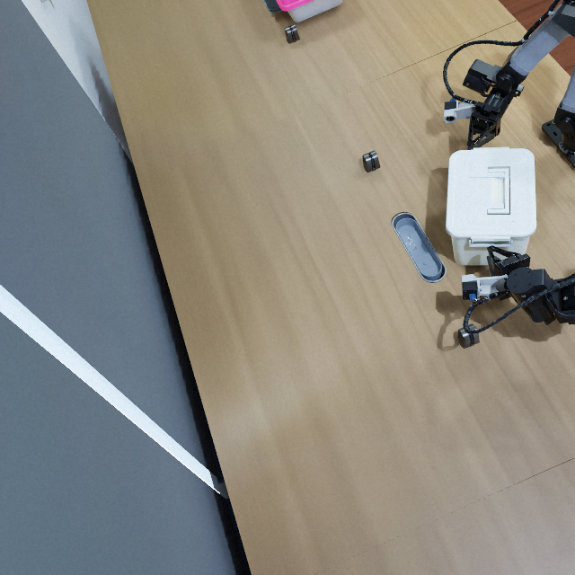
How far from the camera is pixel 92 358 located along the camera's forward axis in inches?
43.53

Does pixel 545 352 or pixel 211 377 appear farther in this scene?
pixel 211 377

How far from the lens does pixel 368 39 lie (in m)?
2.06

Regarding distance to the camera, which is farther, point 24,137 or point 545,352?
point 545,352

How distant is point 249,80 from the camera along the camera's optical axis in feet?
6.86

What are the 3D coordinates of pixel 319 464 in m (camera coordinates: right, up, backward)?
(0.069, -0.379, -1.412)

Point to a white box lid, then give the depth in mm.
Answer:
(497, 199), 1478 mm

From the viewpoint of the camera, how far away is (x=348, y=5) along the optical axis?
2.17m

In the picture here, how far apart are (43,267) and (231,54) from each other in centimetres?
135.6

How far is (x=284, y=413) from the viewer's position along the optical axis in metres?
1.49

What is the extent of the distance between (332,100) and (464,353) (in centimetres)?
90.0

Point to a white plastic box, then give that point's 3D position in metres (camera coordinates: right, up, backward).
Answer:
(461, 248), at (0.397, 0.089, -1.500)

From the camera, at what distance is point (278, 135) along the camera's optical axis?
6.357ft

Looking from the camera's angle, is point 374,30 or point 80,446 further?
point 374,30

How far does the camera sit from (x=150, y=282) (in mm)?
1806

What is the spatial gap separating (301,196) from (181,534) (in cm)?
95.2

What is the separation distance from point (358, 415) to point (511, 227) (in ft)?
1.73

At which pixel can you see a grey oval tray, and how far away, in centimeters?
[409, 237], 168.0 centimeters

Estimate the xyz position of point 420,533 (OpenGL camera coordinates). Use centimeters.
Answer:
(26.1, -48.4, -129.4)

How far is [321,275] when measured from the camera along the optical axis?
1.65m
